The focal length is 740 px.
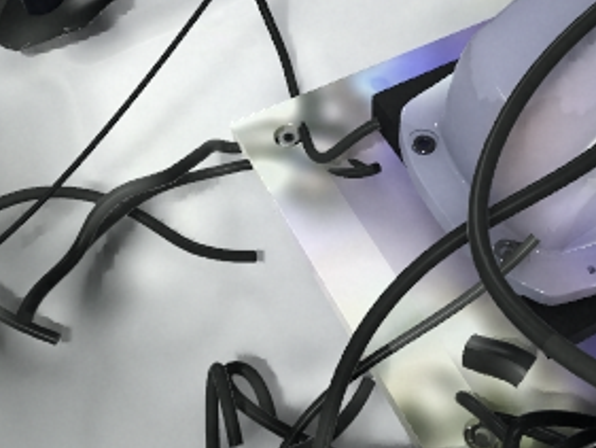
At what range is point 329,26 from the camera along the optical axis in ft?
1.634

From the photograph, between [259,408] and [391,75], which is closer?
[259,408]

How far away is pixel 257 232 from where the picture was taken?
0.409 meters

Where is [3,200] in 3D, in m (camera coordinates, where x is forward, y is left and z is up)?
(0.389, 0.153, 0.012)

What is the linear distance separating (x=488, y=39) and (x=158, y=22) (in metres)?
0.257

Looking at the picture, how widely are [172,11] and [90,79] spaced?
78 mm

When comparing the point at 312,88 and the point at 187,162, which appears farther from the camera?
the point at 312,88

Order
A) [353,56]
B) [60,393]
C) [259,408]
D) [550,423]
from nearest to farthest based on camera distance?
[550,423]
[259,408]
[60,393]
[353,56]

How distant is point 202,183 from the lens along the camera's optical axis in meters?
0.431

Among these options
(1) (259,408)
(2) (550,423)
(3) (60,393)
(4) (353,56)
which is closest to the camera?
(2) (550,423)

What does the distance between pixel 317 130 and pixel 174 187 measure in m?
0.089

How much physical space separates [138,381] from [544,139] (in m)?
0.222

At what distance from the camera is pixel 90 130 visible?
18.14 inches

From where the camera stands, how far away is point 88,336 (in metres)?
0.381

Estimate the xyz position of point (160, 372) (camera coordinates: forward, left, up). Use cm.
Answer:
(36.6, 6.8, -7.4)

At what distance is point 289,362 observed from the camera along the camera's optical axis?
36.4 centimetres

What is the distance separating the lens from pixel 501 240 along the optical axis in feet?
1.130

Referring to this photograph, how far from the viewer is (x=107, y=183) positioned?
436 mm

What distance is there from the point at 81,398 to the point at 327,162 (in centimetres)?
17.4

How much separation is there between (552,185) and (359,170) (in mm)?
168

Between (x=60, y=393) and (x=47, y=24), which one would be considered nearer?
(x=60, y=393)

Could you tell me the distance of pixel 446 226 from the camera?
35.9 cm

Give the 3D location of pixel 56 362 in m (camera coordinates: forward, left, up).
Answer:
(0.374, 0.122, -0.070)
